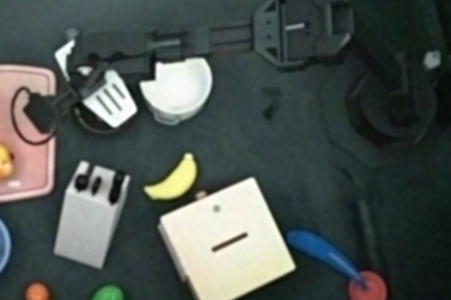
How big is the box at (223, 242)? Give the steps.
True size ~ 17.1 cm
Opposite edges: (200, 192), (247, 292)
Apparent size = sqrt((247 - 200)**2 + (292 - 192)**2) = 110 px
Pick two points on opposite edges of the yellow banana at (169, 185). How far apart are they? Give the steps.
True size ~ 8.1 cm
Opposite edges: (154, 198), (194, 165)
Apparent size = sqrt((194 - 154)**2 + (198 - 165)**2) = 52 px
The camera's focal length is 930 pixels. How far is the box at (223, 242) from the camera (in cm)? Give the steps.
Distance from the camera = focal length * true size / apparent size = 930 * 17.1 / 110 = 144.6 cm
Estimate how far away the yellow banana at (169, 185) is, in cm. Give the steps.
Distance from the camera = focal length * true size / apparent size = 930 * 8.1 / 52 = 144.9 cm
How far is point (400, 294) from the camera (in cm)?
142.9
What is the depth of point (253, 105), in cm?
153.1
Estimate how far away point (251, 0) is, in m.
1.603
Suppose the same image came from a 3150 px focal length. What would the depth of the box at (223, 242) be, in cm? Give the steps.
Distance from the camera = focal length * true size / apparent size = 3150 * 17.1 / 110 = 489.7 cm
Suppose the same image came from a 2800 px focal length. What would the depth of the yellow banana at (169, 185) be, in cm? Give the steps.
Distance from the camera = focal length * true size / apparent size = 2800 * 8.1 / 52 = 436.2 cm
